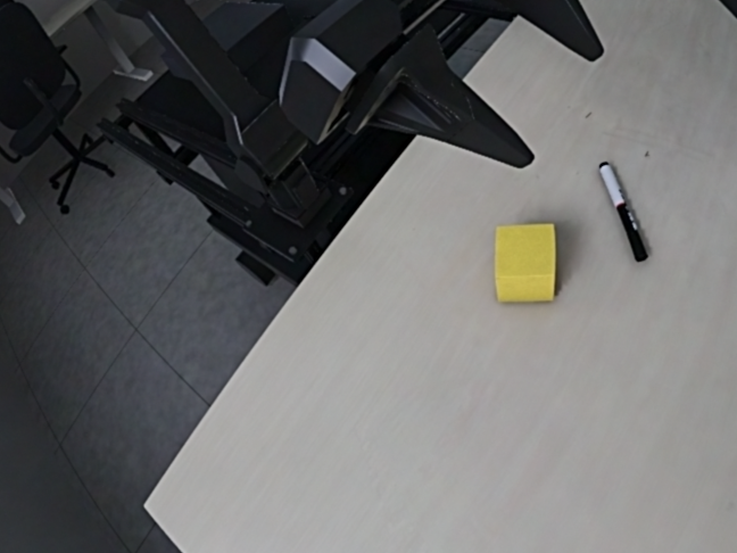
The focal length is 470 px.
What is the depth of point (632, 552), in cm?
33.4
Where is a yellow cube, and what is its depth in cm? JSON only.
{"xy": [532, 279], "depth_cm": 45.2}
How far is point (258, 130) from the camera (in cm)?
45.6
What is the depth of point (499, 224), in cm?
55.6
